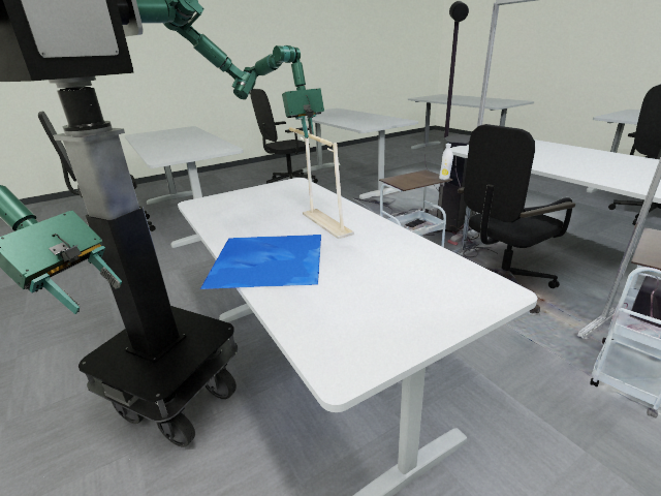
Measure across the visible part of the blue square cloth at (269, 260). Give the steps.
Real span ≈ 39.8 cm
Opposite edges: (214, 263), (319, 259)
Apparent span = √((319 − 214)² + (263 − 259)²) = 105 px
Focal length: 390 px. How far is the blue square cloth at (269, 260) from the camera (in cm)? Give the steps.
Depth = focal length × real span ÷ apparent span = 390 × 39.8 ÷ 105 = 147.8 cm
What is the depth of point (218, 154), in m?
3.116
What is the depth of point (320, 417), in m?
1.714
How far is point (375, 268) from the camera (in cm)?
138.4
